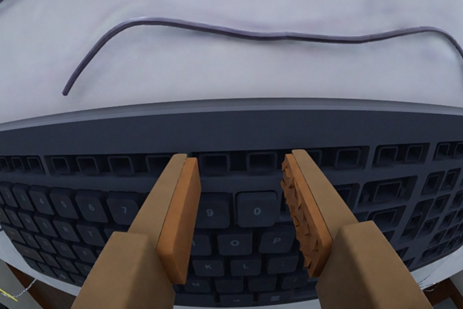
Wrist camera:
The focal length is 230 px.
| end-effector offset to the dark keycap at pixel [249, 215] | 0.4 centimetres to the right / 2.7 centimetres down / 1.0 centimetres forward. |
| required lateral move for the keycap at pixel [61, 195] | Left. |
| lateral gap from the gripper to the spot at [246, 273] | 0.4 centimetres to the right. |
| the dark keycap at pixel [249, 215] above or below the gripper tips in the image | Below. |
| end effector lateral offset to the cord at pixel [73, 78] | 7.4 centimetres to the left. |
